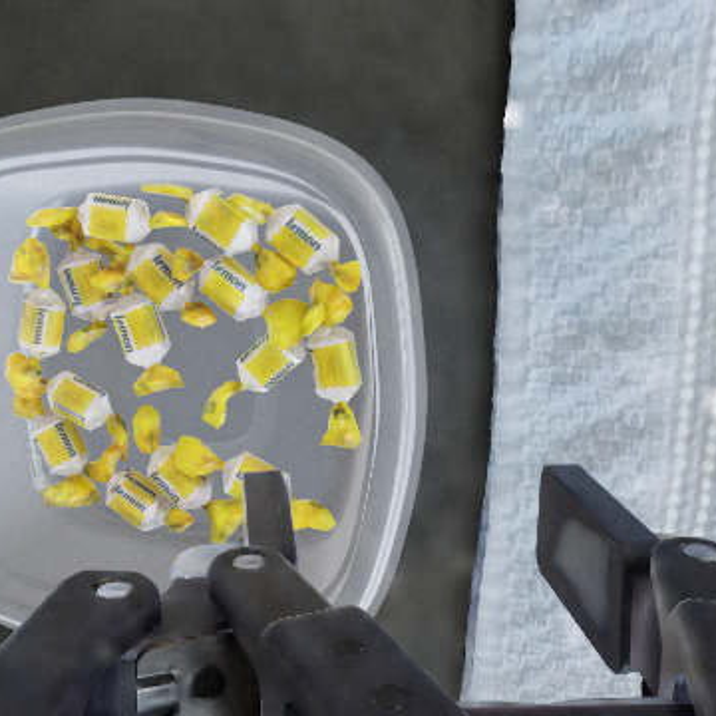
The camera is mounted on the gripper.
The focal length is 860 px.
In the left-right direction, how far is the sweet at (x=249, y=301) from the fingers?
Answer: 27 millimetres left
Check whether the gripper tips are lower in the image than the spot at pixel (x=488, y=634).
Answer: no
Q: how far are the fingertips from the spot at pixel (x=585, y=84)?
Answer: ~152 millimetres
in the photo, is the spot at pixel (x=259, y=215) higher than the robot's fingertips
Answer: yes
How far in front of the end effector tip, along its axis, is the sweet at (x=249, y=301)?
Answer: ~126 millimetres
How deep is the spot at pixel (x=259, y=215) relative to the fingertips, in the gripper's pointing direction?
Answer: ~128 millimetres
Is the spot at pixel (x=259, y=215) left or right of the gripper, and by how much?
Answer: 24 millimetres left
